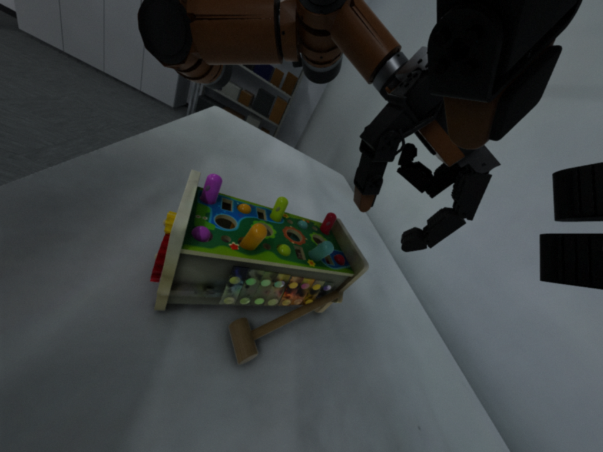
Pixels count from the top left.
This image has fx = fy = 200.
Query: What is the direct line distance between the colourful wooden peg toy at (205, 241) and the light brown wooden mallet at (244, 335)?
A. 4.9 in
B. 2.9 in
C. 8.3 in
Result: A
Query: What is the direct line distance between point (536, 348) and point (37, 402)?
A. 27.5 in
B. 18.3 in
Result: A
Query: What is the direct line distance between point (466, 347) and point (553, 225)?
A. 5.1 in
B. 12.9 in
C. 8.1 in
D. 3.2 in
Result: B
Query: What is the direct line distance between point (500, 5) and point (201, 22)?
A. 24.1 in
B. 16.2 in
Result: B
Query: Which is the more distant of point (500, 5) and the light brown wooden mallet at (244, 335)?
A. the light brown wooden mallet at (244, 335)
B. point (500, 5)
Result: A
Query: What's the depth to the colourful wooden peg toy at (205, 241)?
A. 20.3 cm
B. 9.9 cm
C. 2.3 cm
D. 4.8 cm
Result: A
